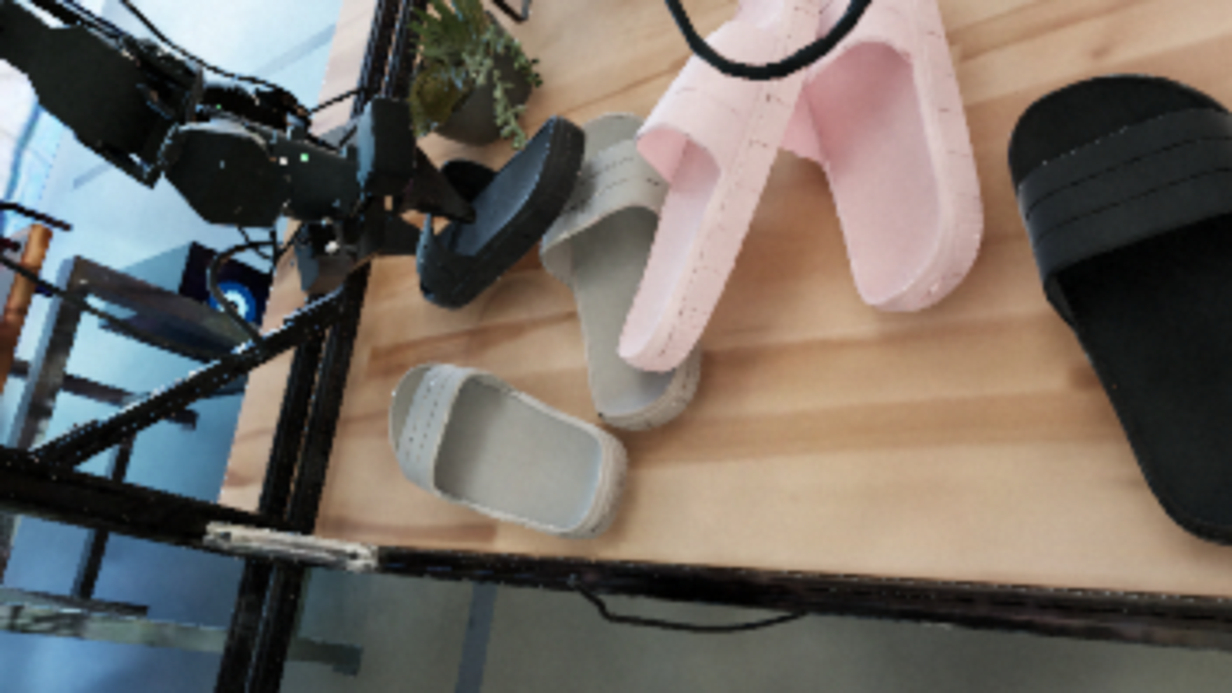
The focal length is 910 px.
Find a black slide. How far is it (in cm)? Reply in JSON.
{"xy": [442, 271], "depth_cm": 70.2}
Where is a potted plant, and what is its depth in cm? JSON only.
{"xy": [449, 85], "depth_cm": 76.5}
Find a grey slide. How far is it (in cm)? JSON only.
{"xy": [505, 470], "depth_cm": 65.3}
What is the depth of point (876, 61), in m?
0.511
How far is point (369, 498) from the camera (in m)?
0.790
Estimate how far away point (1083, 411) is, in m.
0.436
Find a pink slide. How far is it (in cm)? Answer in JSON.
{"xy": [726, 124], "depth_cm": 49.5}
